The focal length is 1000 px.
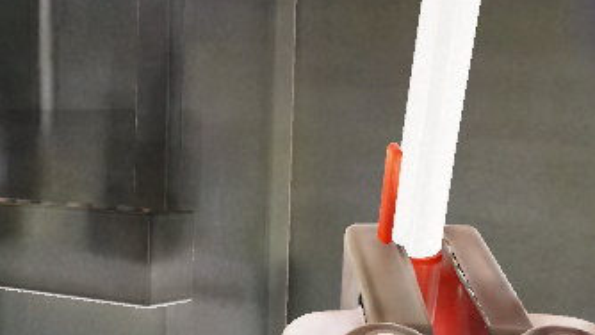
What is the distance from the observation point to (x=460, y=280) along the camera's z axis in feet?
0.47

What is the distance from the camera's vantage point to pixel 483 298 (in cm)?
13.7

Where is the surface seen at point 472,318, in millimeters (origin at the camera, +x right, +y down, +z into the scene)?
(24, 20, 136)

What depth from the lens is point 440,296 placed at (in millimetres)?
154

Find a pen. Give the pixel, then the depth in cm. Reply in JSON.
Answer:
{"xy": [419, 148], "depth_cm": 14.5}

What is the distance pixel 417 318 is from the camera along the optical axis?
13.1 cm

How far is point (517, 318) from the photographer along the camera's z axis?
13.2 centimetres

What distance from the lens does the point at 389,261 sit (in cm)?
14.7

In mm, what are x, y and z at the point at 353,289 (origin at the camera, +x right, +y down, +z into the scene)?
(9, 19, 153)

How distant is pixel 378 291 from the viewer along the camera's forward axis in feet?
0.45

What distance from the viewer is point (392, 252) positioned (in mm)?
150
